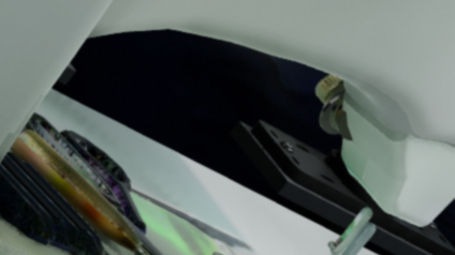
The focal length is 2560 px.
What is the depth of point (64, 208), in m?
1.40
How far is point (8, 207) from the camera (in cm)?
135.8
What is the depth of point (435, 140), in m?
1.49
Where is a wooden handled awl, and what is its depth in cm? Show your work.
Pixel: (60, 178)
Edge pixels: (104, 235), (122, 216)
Apparent size = √((122 − 104)² + (235 − 216)²) = 26 px
Real size ≈ 1.5 cm
Distance = focal length × real size ÷ apparent size = 2560 × 1.5 ÷ 26 = 147.7 cm
